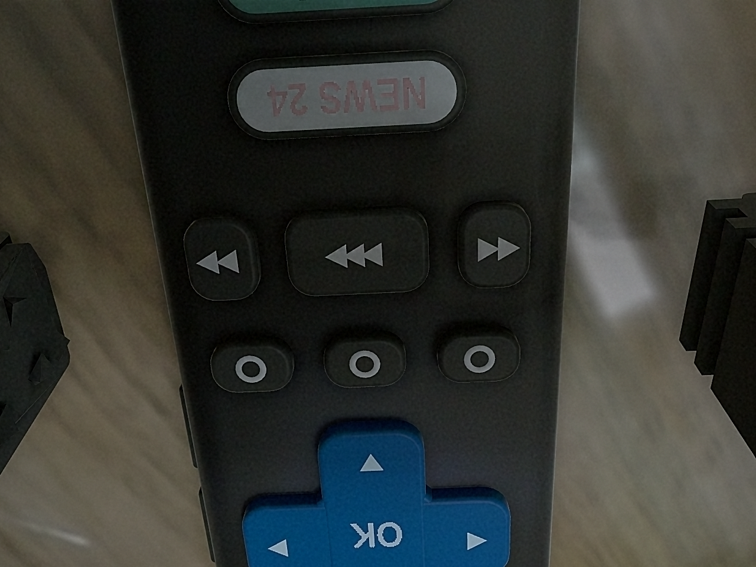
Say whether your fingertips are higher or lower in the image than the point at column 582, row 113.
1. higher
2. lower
2. lower
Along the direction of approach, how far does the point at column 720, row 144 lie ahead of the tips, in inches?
0.7 in
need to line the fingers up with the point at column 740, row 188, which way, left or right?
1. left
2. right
2. right
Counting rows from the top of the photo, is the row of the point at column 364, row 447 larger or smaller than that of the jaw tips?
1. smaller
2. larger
2. larger
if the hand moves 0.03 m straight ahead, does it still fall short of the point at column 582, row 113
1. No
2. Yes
1. No
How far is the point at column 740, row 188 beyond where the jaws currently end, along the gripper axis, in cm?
1.6 cm
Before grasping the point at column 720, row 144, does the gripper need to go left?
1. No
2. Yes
1. No
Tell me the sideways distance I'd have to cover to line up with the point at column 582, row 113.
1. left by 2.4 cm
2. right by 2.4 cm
2. right by 2.4 cm
